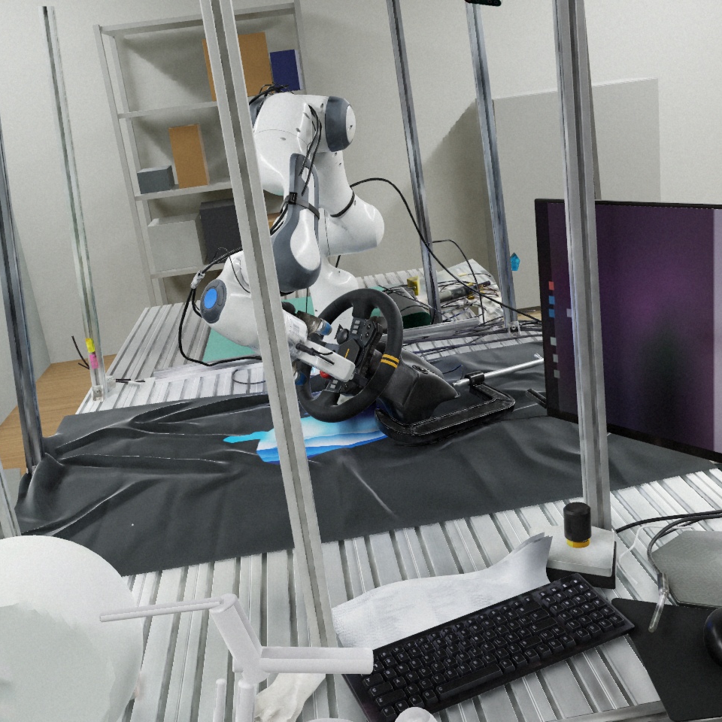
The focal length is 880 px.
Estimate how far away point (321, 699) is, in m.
1.006
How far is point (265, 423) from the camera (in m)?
1.855
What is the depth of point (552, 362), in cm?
128.1
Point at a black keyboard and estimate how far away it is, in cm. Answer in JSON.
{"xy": [425, 665], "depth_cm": 101.1}
